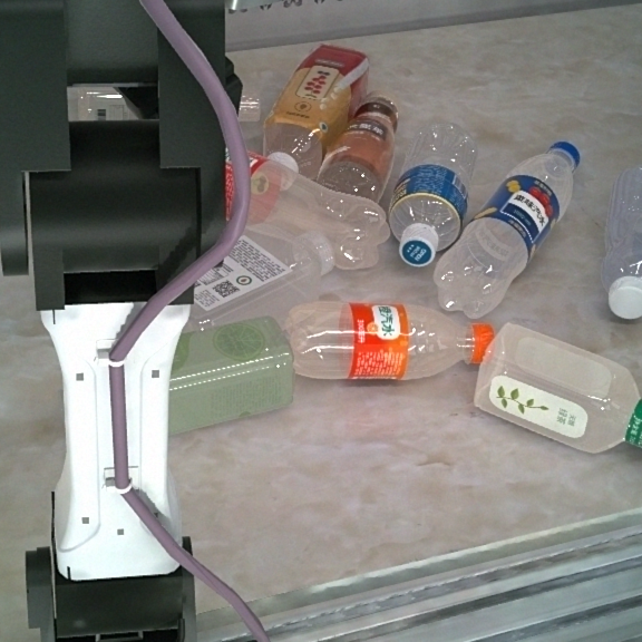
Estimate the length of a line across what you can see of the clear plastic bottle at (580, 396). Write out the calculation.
Physical size ~ 6.8 cm
Endpoints: (562, 442), (597, 354)
Apparent size = sqrt((597 - 562)**2 + (442 - 354)**2) = 95 px
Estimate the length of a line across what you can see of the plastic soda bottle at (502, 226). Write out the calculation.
Physical size ~ 5.8 cm
Endpoints: (480, 209), (535, 252)
Apparent size = sqrt((535 - 480)**2 + (252 - 209)**2) = 70 px
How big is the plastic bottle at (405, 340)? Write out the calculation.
Physical size ~ 14.4 cm
Endpoints: (289, 339), (479, 341)
Apparent size = sqrt((479 - 289)**2 + (341 - 339)**2) = 190 px
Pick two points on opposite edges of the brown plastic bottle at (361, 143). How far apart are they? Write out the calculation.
Physical size ~ 5.4 cm
Endpoints: (337, 134), (394, 157)
Apparent size = sqrt((394 - 337)**2 + (157 - 134)**2) = 61 px
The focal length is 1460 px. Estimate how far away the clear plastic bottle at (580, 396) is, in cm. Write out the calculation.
Distance from the camera = focal length * physical size / apparent size = 1460 * 6.8 / 95 = 104.5 cm
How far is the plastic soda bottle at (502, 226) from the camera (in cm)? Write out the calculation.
Distance from the camera = focal length * physical size / apparent size = 1460 * 5.8 / 70 = 121.0 cm
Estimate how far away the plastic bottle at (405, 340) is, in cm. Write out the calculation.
Distance from the camera = focal length * physical size / apparent size = 1460 * 14.4 / 190 = 110.7 cm
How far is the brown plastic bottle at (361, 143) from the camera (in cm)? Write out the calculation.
Distance from the camera = focal length * physical size / apparent size = 1460 * 5.4 / 61 = 129.2 cm
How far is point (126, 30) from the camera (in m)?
0.58
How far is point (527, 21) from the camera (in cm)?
159.3
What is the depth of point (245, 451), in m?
1.04
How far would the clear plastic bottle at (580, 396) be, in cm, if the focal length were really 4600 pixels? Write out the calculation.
Distance from the camera = focal length * physical size / apparent size = 4600 * 6.8 / 95 = 329.3 cm
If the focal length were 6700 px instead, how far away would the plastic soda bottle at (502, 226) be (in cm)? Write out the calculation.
Distance from the camera = focal length * physical size / apparent size = 6700 * 5.8 / 70 = 555.1 cm
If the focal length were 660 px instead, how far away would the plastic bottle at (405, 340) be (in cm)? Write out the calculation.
Distance from the camera = focal length * physical size / apparent size = 660 * 14.4 / 190 = 50.0 cm
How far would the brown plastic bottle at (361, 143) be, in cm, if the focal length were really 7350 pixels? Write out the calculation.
Distance from the camera = focal length * physical size / apparent size = 7350 * 5.4 / 61 = 650.7 cm
